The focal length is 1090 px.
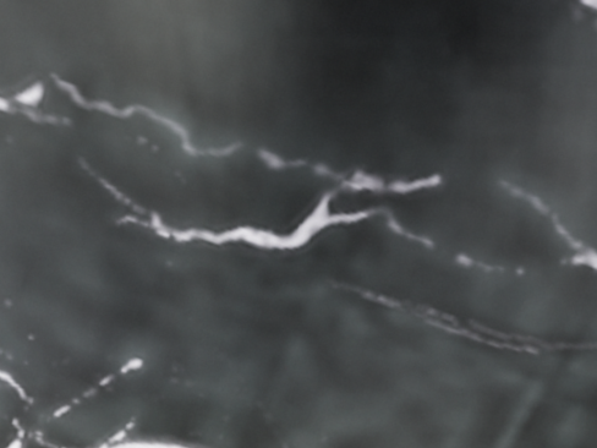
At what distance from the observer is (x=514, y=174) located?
6.03 inches

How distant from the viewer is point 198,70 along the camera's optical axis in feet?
0.497

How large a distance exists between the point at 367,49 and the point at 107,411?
0.075 metres

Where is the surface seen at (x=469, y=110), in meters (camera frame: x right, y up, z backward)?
(0.023, 0.015, -0.150)

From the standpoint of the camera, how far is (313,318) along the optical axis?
0.168 metres

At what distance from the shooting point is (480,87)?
0.148 meters

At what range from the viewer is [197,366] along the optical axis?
175 millimetres

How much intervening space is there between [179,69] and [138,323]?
0.042 m

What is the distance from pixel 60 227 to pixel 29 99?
0.020m

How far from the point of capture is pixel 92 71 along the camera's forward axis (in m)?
0.153

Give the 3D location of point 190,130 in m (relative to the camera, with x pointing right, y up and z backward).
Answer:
(-0.015, 0.013, -0.156)

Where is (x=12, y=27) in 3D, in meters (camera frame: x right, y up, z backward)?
(-0.037, 0.026, -0.152)

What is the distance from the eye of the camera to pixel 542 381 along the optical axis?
0.169 meters

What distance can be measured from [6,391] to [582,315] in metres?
0.093

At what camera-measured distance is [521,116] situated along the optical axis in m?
0.149

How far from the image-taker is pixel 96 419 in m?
0.182
